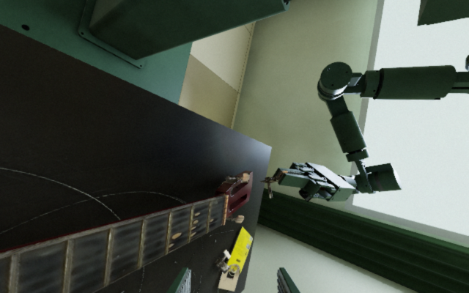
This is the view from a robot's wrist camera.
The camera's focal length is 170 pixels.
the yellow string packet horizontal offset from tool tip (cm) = right by 1.7
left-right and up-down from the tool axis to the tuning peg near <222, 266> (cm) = left by 2.9 / down by 13.6
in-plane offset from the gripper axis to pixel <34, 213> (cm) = left by 20.1 / up by 5.5
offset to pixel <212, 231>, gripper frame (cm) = left by 5.3 / down by 4.5 / forward by 26.0
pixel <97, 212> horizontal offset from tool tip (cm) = left by 17.3
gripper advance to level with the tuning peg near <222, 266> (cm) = 28.8
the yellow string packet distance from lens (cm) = 51.6
